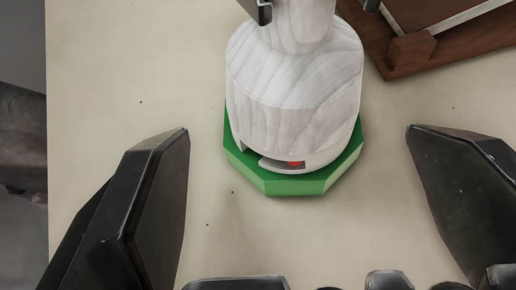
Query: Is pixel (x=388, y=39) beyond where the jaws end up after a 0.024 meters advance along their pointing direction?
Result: Yes.
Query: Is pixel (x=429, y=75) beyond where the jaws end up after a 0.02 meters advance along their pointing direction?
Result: Yes.
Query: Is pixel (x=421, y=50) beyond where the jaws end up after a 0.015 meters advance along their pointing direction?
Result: Yes.
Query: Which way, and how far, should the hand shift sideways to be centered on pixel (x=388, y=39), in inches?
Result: It comes to 1.6 inches right.
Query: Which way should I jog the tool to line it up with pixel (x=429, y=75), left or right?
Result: Right!
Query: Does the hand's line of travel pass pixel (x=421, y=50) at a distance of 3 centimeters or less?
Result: No.
